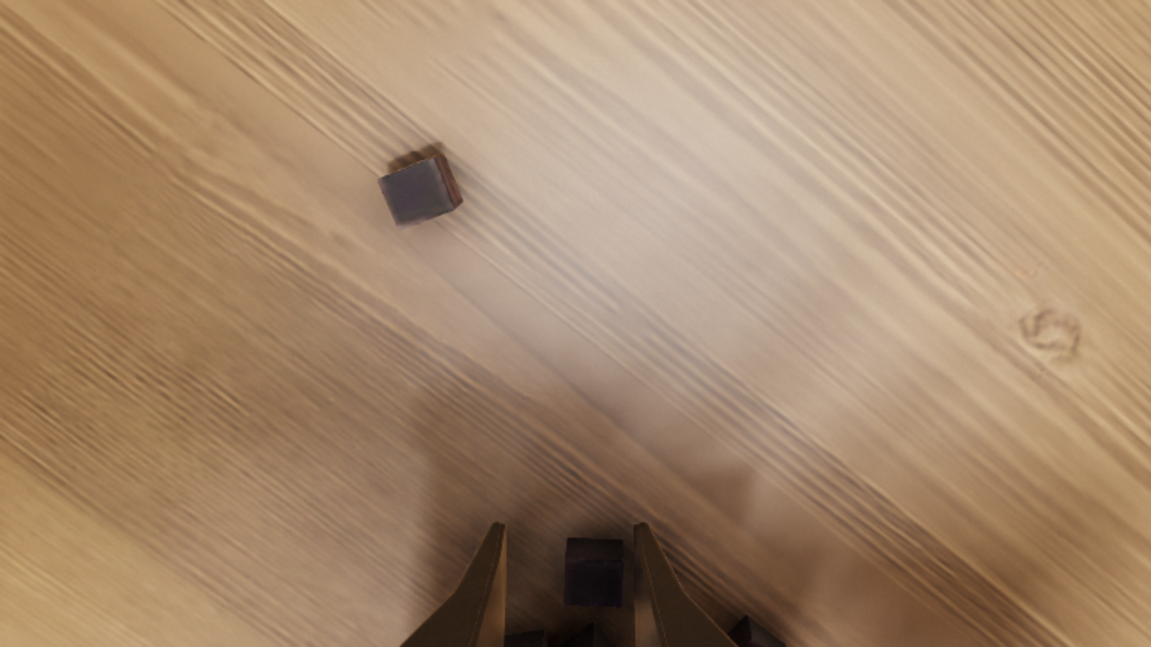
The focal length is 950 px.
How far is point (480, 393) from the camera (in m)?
0.197
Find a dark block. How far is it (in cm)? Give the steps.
Pixel: (432, 184)
Edge pixels: (387, 205), (453, 179)
Size in pixels = sqrt((453 - 387)^2 + (205 - 179)^2) = 71 px
True size: about 1.4 cm
Depth = focal length * true size / size in pixels = 950 * 1.4 / 71 = 18.7 cm
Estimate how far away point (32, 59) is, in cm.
18.3
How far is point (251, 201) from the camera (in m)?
0.189
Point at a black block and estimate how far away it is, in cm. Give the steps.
Pixel: (601, 572)
Edge pixels: (592, 606), (595, 539)
Size in pixels = sqrt((595 - 592)^2 + (606 - 539)^2) = 67 px
True size: about 1.4 cm
Depth = focal length * true size / size in pixels = 950 * 1.4 / 67 = 19.9 cm
